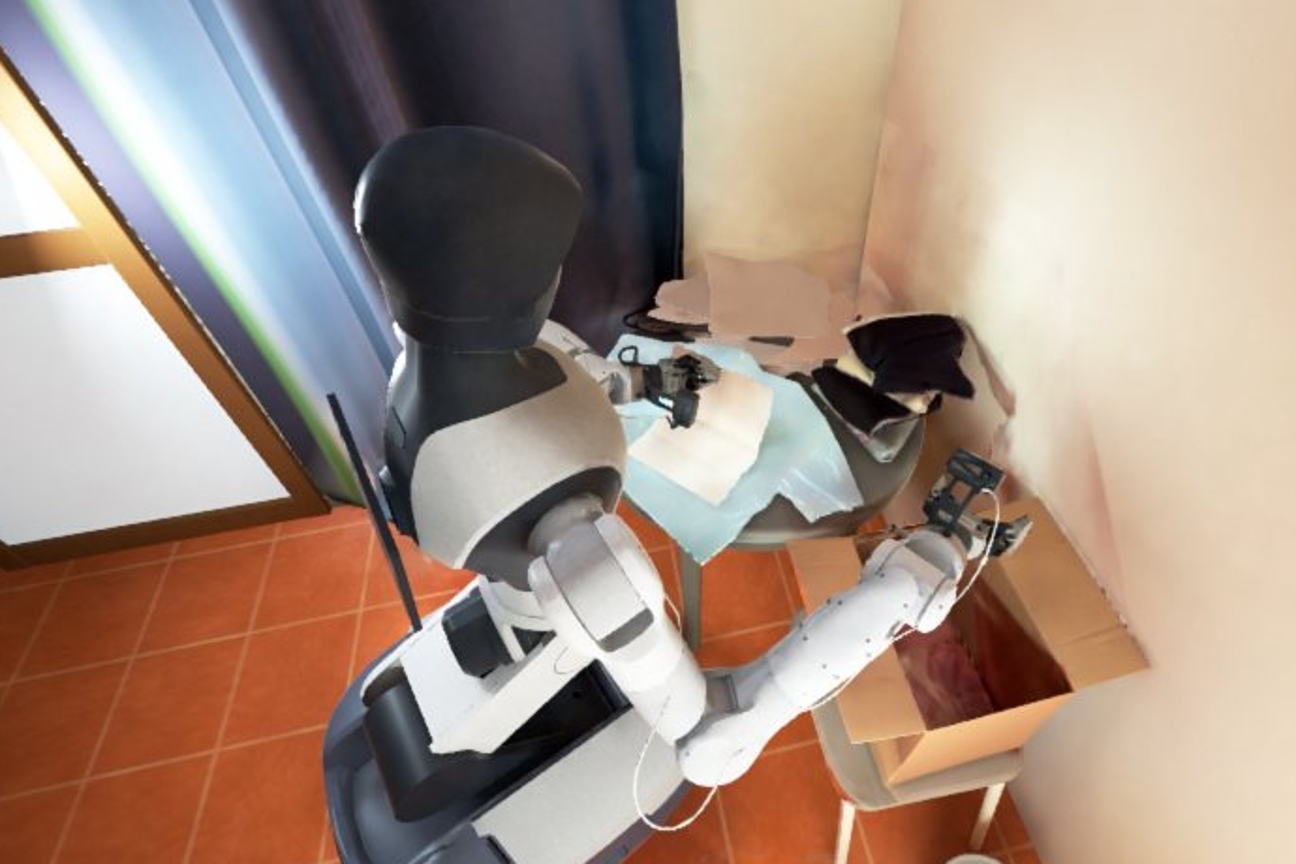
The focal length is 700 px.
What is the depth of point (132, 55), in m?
1.194
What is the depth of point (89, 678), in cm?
180.4
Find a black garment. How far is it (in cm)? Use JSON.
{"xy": [887, 344], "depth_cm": 136.3}
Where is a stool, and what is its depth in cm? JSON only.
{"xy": [846, 757], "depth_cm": 122.7}
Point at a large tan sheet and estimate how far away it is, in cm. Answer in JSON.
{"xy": [744, 286], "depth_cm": 170.7}
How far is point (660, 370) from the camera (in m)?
1.255
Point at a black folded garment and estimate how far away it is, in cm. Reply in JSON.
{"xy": [859, 402], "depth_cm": 135.6}
